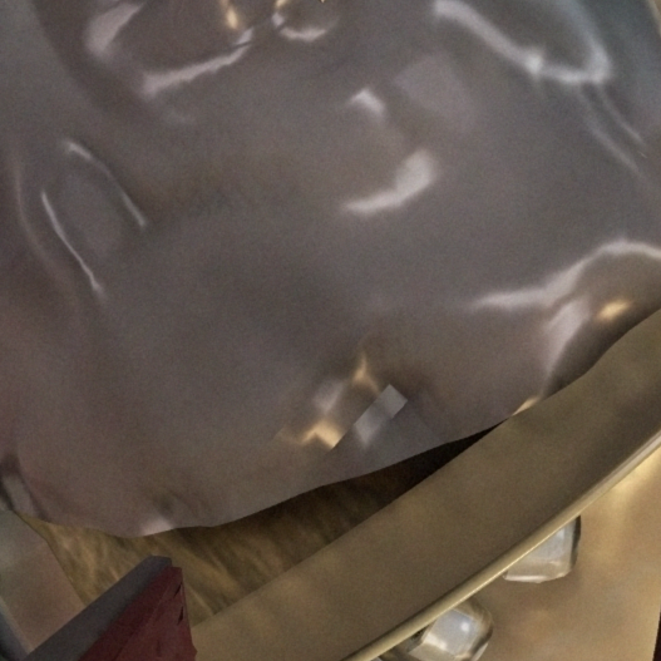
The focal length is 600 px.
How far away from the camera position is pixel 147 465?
18.9cm

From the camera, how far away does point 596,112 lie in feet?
0.534

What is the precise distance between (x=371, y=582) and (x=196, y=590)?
13.0 centimetres

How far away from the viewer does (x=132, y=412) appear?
0.633 ft

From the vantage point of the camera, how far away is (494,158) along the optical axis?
6.54 inches

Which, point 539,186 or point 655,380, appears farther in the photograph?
point 539,186

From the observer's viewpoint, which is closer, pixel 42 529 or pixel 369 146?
pixel 369 146

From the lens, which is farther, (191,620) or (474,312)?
(191,620)

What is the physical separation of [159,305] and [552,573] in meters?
0.160

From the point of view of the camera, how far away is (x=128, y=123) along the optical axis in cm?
21.1

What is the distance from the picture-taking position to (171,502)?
0.190m

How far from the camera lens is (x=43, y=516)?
0.728 ft

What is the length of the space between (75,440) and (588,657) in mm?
221

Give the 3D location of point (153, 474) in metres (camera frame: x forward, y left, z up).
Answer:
(0.188, 0.058, -0.048)

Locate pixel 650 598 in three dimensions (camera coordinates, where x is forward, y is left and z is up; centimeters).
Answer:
(20.2, -12.4, -11.3)

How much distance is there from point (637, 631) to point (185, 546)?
19.7 cm

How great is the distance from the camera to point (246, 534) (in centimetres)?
24.4

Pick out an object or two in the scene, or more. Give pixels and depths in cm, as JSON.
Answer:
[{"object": "crumpled grey sheet", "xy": [376, 233], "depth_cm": 17.0}]
